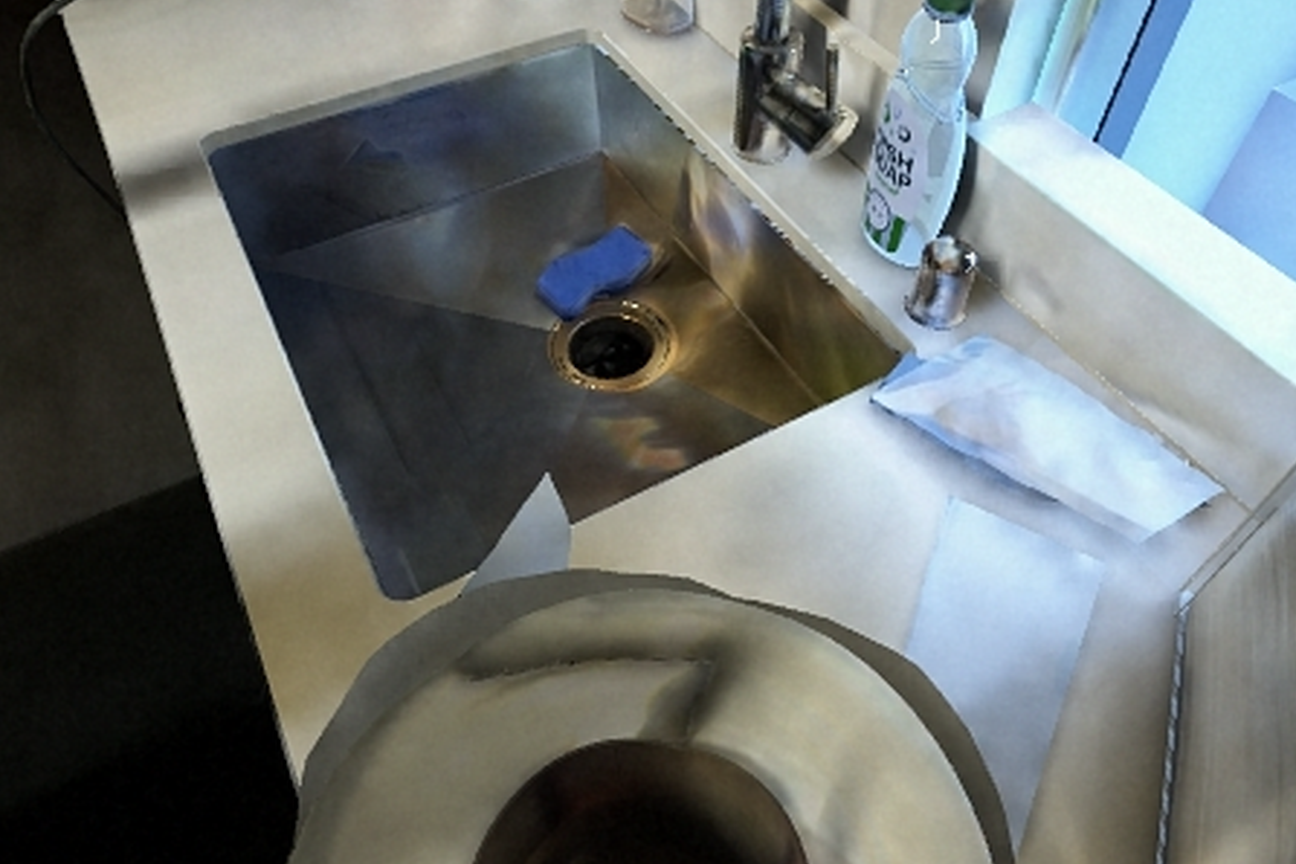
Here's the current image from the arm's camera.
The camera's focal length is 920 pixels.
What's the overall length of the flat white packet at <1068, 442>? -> Roughly 214 mm.
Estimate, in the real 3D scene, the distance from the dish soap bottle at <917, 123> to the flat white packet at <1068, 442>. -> Roughly 248 mm.
